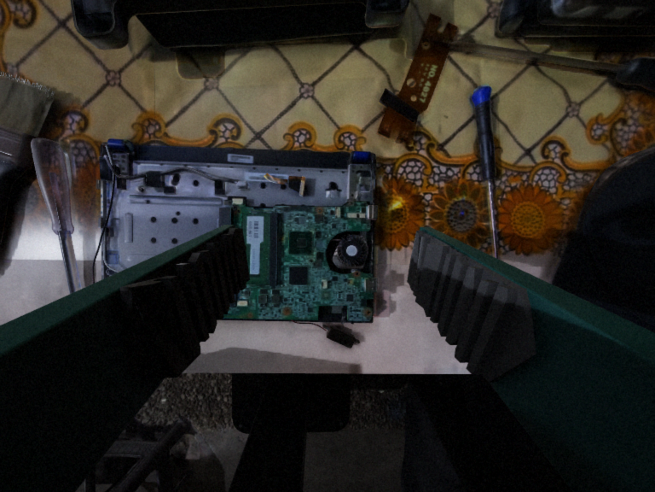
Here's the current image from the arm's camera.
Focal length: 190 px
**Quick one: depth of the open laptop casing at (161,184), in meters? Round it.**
Roughly 0.19 m

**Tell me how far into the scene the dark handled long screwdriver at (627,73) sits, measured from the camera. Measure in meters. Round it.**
Roughly 0.20 m

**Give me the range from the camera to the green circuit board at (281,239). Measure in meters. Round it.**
Roughly 0.19 m

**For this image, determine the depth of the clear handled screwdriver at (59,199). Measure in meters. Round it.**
Roughly 0.19 m

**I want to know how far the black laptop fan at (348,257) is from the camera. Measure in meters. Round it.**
Roughly 0.19 m

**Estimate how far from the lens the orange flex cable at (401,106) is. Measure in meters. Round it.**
Roughly 0.20 m

